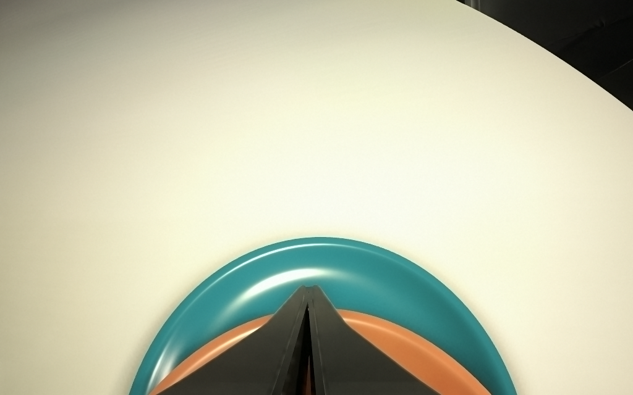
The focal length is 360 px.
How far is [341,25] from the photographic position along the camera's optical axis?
0.842 ft

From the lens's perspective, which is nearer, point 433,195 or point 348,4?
point 433,195

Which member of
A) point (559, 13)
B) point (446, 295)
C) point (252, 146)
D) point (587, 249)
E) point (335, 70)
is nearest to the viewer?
point (446, 295)

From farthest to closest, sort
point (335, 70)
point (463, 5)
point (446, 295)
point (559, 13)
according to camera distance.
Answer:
point (559, 13), point (463, 5), point (335, 70), point (446, 295)

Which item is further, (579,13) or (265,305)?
(579,13)

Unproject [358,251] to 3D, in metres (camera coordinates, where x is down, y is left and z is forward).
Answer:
(0.018, -0.014, 0.121)

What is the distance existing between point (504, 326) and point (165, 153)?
6.04 inches

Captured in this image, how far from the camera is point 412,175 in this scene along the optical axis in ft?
0.515

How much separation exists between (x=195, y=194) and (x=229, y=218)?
0.021 meters

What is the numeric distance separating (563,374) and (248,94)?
0.597 ft

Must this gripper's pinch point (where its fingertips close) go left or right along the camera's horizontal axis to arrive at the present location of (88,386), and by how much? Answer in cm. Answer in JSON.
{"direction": "left", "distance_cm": 6.3}

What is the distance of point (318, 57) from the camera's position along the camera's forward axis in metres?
0.226

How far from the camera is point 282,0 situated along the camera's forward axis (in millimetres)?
286

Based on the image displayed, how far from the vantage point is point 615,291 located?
0.121 m

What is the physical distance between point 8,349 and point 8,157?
9.9 centimetres

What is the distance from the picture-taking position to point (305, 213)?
143 mm

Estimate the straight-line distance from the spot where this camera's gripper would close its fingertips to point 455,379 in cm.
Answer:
4.5

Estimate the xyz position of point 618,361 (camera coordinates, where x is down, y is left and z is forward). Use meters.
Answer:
(0.049, -0.090, 0.106)

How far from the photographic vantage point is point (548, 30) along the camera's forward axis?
39.1 centimetres

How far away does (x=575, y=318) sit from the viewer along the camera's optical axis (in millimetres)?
115

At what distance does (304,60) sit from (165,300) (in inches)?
6.50

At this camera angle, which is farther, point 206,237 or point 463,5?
point 463,5

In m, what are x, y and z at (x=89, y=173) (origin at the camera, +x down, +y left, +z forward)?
(-0.011, 0.100, 0.157)

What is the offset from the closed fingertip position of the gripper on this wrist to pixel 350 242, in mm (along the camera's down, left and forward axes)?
(-14, -14, 18)

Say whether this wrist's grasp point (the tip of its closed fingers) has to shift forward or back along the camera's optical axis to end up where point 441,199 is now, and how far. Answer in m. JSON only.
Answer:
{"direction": "forward", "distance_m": 0.044}

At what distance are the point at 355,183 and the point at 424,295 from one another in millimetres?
58

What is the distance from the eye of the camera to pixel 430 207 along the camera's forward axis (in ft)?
0.477
